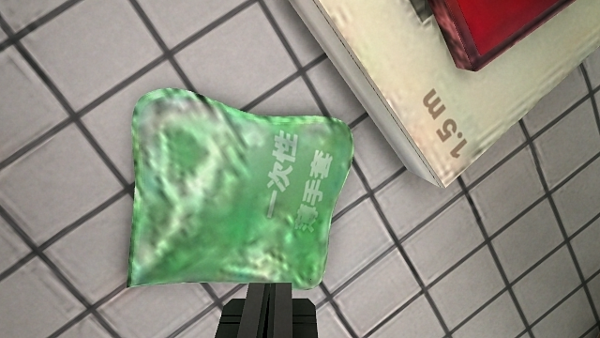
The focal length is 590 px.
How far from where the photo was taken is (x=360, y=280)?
32.3 cm

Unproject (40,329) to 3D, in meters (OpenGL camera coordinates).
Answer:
(-0.117, -0.072, -0.269)

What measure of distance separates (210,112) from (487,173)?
0.537 ft

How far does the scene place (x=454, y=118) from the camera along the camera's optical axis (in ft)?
0.892

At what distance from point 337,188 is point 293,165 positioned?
0.027 meters

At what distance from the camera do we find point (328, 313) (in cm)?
32.2

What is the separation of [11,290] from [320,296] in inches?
5.87

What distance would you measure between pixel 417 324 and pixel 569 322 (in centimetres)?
11.9

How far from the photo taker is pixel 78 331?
275 millimetres

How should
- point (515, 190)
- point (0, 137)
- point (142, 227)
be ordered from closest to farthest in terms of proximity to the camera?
point (0, 137)
point (142, 227)
point (515, 190)

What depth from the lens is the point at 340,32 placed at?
24.1 cm

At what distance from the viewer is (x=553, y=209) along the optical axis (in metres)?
0.359

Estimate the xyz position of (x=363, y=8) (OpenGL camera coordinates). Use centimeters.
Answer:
(2.6, 6.5, -24.2)

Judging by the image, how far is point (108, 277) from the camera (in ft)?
0.897

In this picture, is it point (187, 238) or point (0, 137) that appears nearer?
point (0, 137)

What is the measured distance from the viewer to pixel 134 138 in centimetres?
25.7

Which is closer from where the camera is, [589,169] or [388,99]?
[388,99]

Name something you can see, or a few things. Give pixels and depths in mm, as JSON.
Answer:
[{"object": "cardboard box", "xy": [306, 9], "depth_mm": 254}, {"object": "green plastic packet", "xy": [282, 175], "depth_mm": 275}]
